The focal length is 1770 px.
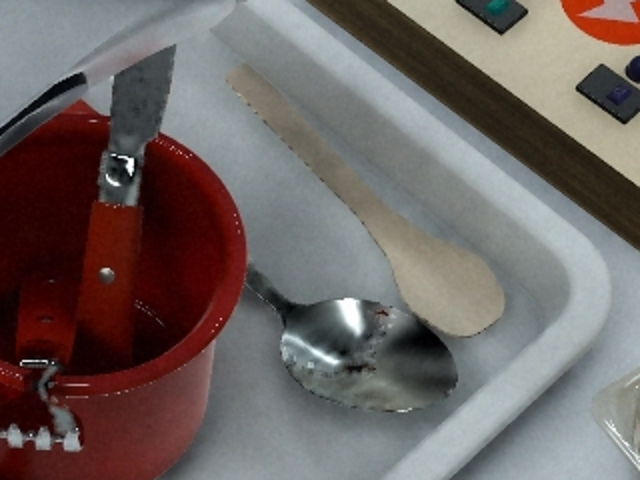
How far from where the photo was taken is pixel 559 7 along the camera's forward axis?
62.1 cm

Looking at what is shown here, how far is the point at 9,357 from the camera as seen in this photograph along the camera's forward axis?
54.1 cm

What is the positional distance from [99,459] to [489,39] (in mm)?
212

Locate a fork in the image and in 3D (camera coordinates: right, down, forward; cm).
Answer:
(35,411), at (-6.8, 4.1, 42.4)

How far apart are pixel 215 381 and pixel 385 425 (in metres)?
0.054

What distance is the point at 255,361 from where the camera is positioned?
552 millimetres

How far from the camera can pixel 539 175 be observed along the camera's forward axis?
0.612m

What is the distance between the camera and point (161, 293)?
549 millimetres

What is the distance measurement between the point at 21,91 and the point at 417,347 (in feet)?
1.062

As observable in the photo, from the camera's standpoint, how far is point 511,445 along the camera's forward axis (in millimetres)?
552

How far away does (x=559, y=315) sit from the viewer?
0.553m

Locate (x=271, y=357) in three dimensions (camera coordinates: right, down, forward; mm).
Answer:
(-15, 37, 553)

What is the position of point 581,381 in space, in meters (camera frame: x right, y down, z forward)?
(0.084, 0.045, 0.568)

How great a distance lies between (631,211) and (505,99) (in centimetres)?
5.7

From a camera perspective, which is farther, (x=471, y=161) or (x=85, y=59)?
(x=471, y=161)

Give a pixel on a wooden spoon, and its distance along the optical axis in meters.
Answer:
(435, 285), 0.573 meters

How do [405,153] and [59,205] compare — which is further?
[405,153]

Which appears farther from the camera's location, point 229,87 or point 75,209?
point 229,87

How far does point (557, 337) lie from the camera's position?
539mm
